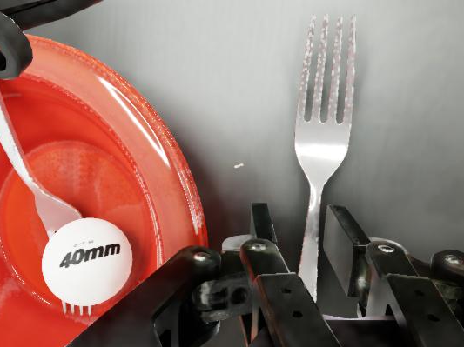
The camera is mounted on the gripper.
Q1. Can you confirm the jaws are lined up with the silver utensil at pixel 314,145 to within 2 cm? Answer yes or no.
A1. no

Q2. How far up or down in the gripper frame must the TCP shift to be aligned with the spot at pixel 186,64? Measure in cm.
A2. The up/down move of the end effector in its own frame that lines it up with the spot at pixel 186,64 is 7 cm up.

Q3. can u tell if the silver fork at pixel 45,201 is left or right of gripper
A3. Measured against the claw, the silver fork at pixel 45,201 lies left.

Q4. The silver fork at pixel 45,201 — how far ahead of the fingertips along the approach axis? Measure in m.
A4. The approach depth from the fingertips to the silver fork at pixel 45,201 is about 0.02 m.

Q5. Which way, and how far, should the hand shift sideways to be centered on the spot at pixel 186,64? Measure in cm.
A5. The side-to-side move that centers the gripper on the spot at pixel 186,64 is 5 cm to the left.

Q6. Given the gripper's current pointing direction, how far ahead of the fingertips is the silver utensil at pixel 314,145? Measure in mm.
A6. The gripper's remaining advance to be level with the silver utensil at pixel 314,145 is 17 mm.

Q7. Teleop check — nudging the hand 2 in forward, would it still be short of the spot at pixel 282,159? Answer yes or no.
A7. no

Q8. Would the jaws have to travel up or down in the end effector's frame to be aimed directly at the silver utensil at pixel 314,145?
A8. For pointing at the silver utensil at pixel 314,145, the required vertical shift in gripper coordinates is up.

